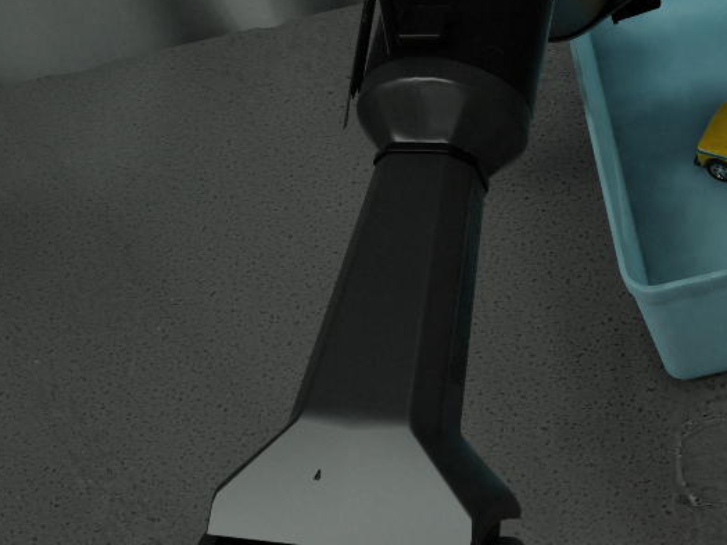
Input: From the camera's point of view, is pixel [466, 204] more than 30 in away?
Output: No
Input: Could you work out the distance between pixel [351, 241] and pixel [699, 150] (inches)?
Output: 15.6 in or so.
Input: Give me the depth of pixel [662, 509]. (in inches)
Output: It's about 26.0 in away.
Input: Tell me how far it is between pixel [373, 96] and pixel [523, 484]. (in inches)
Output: Around 12.9 in, point to point.
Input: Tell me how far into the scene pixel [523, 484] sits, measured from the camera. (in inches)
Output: 27.3 in from the camera.
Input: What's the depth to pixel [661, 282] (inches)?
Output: It's 29.0 in away.
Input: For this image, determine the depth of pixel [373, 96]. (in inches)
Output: It's 16.6 in away.
